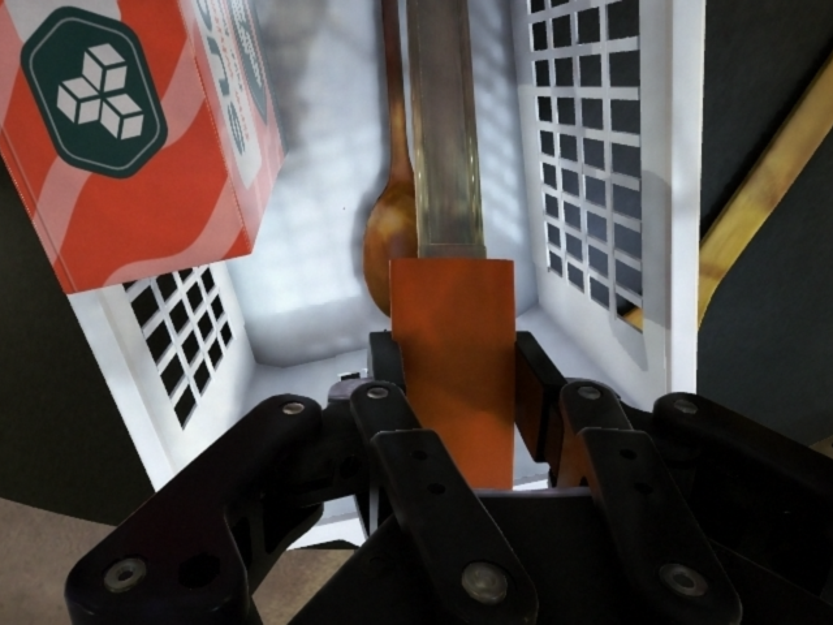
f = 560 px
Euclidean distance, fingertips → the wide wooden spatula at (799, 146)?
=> I estimate 9.0 in.
